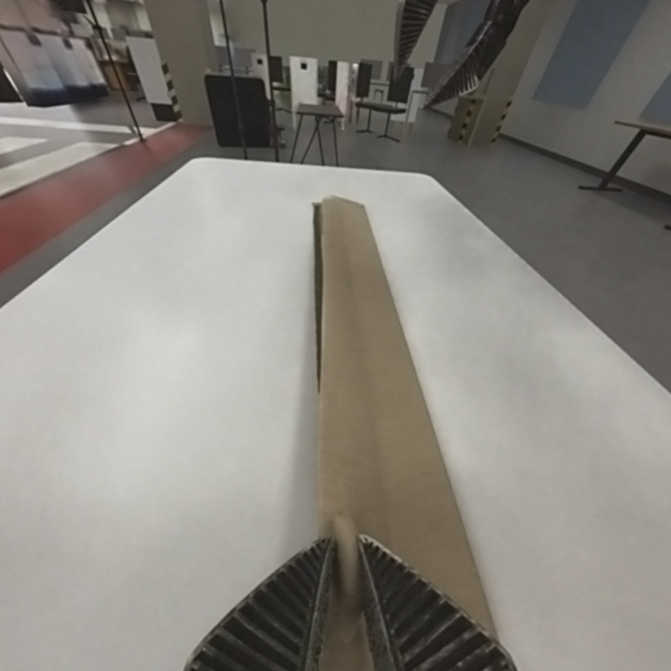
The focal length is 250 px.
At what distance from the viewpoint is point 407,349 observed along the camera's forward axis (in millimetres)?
228

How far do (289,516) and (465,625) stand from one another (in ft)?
0.328

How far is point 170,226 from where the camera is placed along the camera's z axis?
1.188 feet

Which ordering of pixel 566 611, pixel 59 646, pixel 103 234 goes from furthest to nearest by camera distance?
pixel 103 234 > pixel 566 611 > pixel 59 646

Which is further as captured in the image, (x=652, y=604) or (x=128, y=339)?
(x=128, y=339)

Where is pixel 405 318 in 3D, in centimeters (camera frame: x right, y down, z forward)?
(7.3, -1.8, 26.5)

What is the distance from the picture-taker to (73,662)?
3.93 inches

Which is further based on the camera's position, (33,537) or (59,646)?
(33,537)

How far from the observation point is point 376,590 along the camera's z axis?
70 mm

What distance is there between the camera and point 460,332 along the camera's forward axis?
257 millimetres

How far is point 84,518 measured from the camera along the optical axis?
13.1 cm

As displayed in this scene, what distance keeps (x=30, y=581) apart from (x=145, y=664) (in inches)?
2.67

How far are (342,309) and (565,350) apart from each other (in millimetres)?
226

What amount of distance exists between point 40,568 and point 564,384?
361mm

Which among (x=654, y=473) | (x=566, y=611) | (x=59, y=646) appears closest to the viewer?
(x=59, y=646)

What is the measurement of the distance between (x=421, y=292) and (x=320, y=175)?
46.5cm

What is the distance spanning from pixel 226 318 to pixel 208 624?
203mm

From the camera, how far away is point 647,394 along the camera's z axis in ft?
0.725

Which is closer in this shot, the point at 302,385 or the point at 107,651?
the point at 107,651

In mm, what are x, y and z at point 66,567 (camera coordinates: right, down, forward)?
(-129, 110, 118)

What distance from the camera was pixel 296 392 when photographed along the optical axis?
0.194 m

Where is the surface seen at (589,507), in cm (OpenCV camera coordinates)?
(15.6, 10.6, 15.5)

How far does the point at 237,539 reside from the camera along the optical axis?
0.131m
